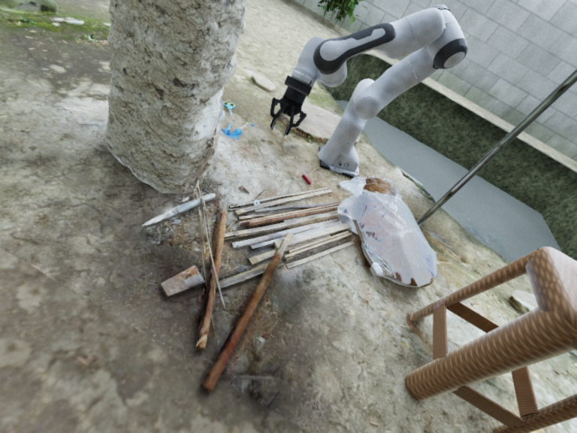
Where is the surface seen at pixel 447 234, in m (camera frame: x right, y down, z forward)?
(0.762, 0.088, 1.434)

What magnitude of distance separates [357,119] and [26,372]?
1.305 meters

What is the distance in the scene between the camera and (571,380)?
109.0cm

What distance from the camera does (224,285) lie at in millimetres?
808

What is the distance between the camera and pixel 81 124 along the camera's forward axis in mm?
1019

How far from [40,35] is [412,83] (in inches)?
61.32

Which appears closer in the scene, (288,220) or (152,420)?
(152,420)

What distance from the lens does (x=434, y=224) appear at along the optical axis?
1.446 m

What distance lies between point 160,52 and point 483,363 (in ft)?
3.312

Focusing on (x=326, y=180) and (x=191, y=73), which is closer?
(x=191, y=73)

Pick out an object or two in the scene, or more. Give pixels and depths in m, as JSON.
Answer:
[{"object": "wooden slat", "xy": [259, 231], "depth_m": 0.977}, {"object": "woven stool", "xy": [463, 362], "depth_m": 0.698}, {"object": "wooden stick", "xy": [257, 297], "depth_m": 0.801}]

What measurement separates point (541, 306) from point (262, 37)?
250.1cm

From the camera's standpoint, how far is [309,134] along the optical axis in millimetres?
1521

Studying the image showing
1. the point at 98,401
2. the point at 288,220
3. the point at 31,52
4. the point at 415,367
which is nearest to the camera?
the point at 98,401

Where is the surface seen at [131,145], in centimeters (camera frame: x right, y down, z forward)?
(-47.8, -21.5, 90.7)

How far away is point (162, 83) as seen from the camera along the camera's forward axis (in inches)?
29.32

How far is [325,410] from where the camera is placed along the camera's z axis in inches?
27.70

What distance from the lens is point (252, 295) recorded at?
0.803 m
